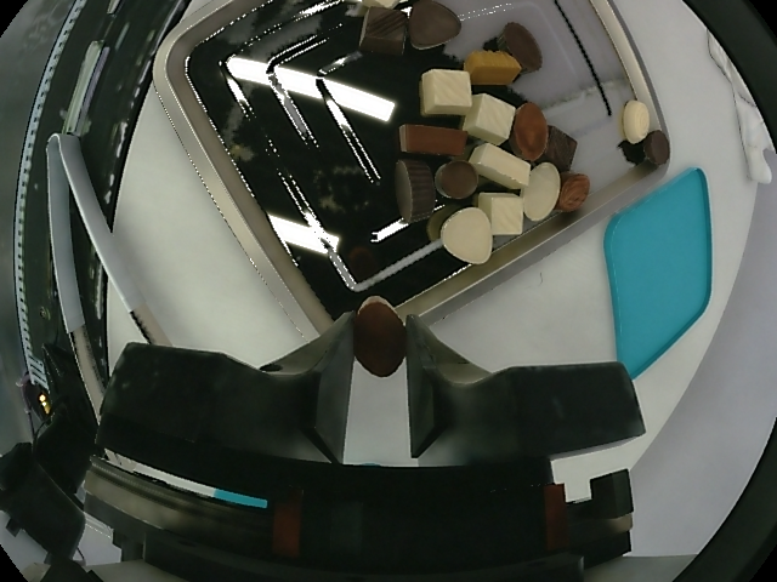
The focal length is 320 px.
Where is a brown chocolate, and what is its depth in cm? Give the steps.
Pixel: (378, 347)
Edges: (380, 295), (380, 377)
Apparent size = 377 - 295 = 82 px
True size: about 3.9 cm
Depth = focal length * true size / apparent size = 320 * 3.9 / 82 = 15.2 cm
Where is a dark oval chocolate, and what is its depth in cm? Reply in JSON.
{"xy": [517, 40], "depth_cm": 14.5}
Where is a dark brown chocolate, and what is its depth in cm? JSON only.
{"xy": [464, 173], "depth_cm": 17.1}
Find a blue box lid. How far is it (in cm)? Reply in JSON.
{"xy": [671, 251], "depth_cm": 23.3}
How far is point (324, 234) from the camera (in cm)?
18.7
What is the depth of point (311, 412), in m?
0.07
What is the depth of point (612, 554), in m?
0.02
